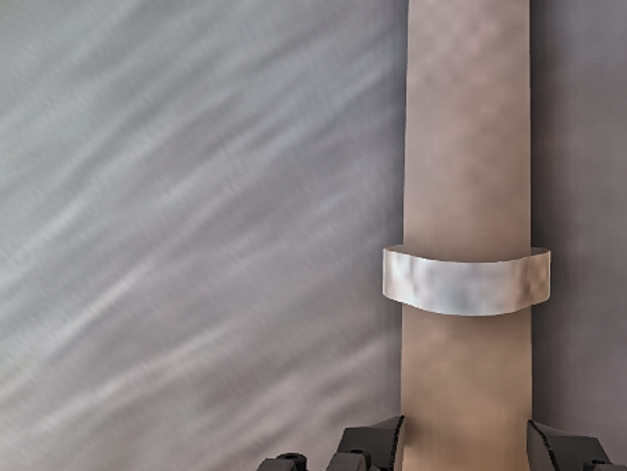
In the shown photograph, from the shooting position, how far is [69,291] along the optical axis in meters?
0.257

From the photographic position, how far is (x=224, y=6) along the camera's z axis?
0.242 m

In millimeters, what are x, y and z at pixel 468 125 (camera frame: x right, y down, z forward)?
(41, -29, 223)

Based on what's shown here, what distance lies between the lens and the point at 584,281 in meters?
0.235

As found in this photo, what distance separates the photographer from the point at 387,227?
24.1 cm

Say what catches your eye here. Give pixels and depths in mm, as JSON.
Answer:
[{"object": "silvery-white curved band", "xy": [447, 277], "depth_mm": 199}]

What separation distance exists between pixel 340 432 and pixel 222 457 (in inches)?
1.42

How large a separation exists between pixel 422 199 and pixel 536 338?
5.3 cm

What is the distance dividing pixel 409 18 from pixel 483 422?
0.111 meters

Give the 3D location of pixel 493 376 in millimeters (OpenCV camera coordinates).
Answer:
(49, 38, 227)

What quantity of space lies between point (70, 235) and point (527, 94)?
137mm

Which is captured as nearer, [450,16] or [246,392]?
[450,16]

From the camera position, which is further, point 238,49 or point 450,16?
point 238,49

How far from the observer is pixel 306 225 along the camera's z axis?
245 millimetres

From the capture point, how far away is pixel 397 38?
0.236 meters

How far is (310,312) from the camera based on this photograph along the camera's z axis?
0.247 m

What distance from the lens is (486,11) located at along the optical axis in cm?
22.1
